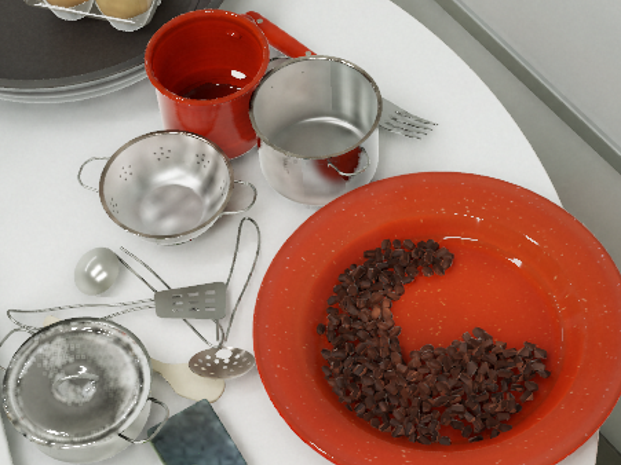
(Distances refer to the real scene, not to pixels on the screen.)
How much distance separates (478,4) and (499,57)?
0.164 feet

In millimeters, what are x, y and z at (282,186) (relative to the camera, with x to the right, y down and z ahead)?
(-20, -34, 1396)

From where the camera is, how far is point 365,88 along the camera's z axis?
1.401m

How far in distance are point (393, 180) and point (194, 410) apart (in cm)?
23.0

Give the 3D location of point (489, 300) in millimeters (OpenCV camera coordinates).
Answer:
(126, 48, 1351)

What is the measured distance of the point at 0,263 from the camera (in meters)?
1.394

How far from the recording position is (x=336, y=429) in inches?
50.38

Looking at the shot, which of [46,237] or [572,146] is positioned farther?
[572,146]

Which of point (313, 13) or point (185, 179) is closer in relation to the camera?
point (185, 179)

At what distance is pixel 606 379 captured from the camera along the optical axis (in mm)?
1288

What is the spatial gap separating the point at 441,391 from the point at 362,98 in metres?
0.241

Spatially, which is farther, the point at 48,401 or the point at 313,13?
the point at 313,13

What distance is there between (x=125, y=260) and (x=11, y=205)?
10.3 cm

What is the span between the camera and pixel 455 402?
129.8cm

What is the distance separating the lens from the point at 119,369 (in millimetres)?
1286

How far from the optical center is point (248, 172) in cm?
143.1

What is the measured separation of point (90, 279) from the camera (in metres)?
1.365
